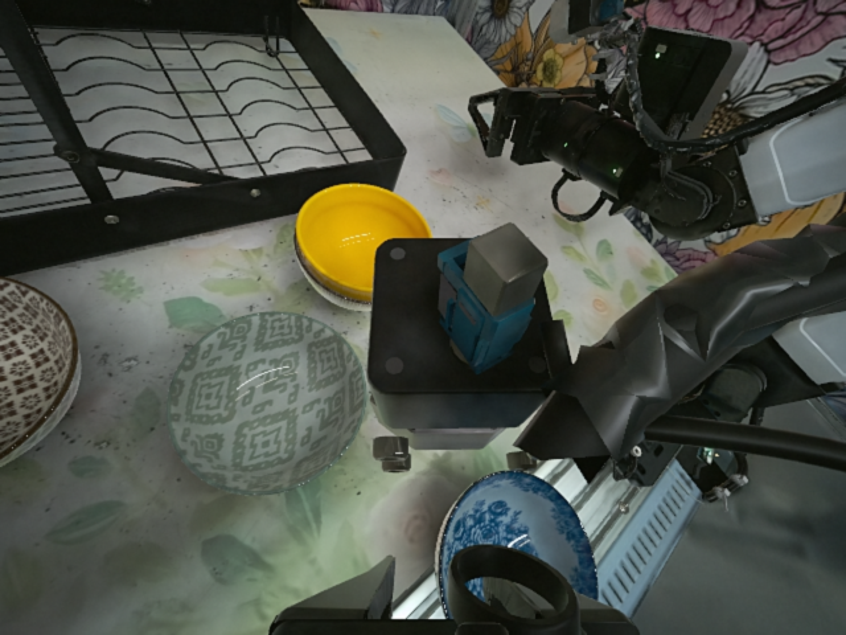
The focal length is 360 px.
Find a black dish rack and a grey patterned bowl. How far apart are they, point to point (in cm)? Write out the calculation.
Black dish rack: pixel (168, 222), depth ≈ 27.3 cm
Grey patterned bowl: pixel (239, 435), depth ≈ 25.1 cm
Gap across the image ≈ 16.8 cm
Depth gap = 27.3 − 25.1 = 2.2 cm
Straight-line distance = √(gap across the image² + depth gap²) = √(16.8² + 2.2²) = 16.9 cm
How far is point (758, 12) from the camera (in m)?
0.45
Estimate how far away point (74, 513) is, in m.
0.22
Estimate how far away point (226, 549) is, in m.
0.23
